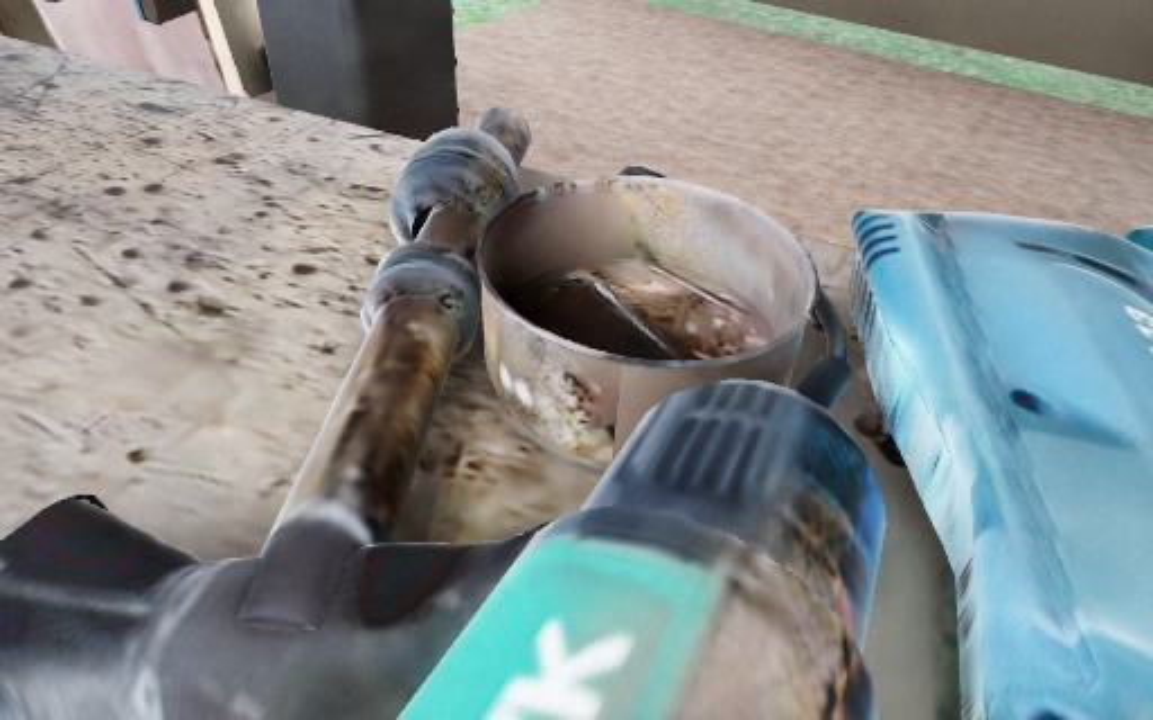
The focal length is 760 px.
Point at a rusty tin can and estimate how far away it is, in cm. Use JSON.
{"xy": [640, 284], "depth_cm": 29.2}
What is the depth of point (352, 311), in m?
0.286
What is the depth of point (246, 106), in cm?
43.2
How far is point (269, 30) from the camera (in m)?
0.727
